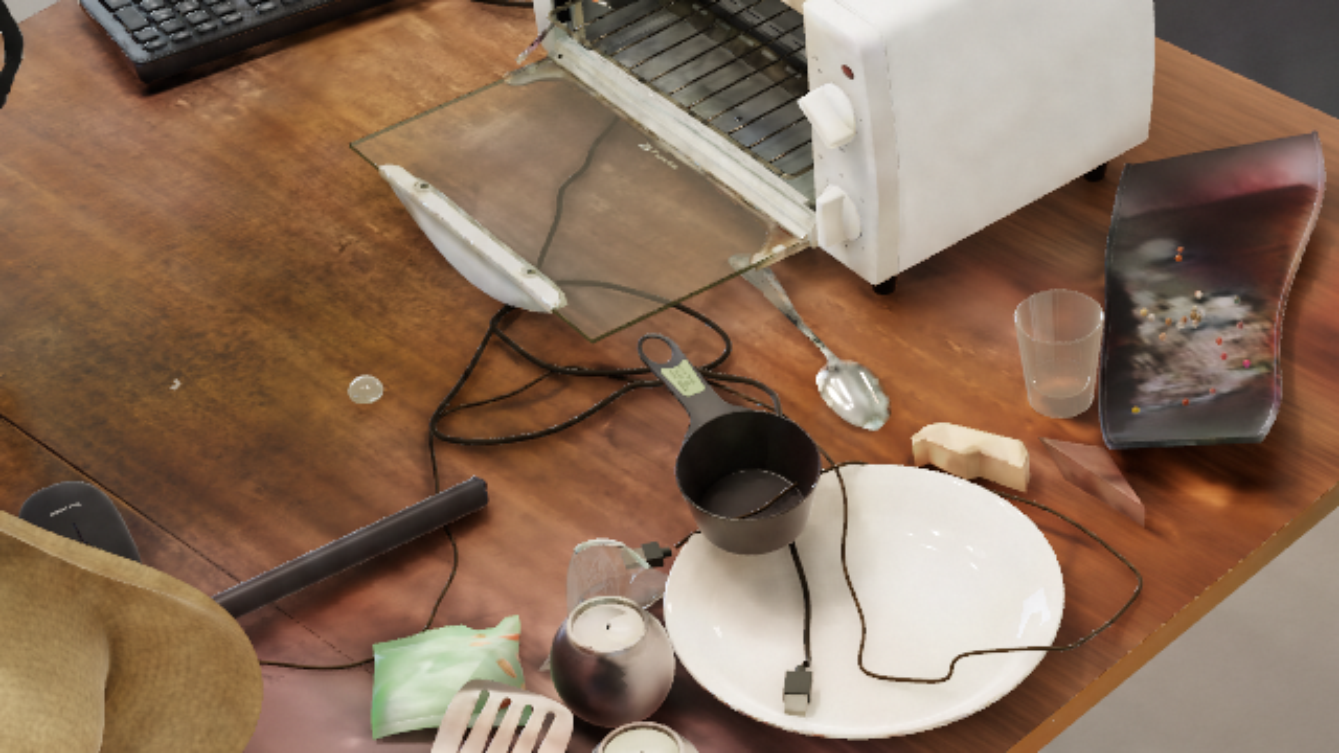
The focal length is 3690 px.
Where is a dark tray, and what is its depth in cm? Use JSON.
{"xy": [1247, 226], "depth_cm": 229.3}
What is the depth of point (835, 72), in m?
2.197
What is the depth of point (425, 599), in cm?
211.3
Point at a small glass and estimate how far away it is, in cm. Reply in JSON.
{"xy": [1065, 335], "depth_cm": 220.1}
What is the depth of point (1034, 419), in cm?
219.4
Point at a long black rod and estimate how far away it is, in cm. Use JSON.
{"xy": [312, 574], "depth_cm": 210.6}
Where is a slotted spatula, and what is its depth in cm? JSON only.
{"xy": [519, 699], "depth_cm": 200.0}
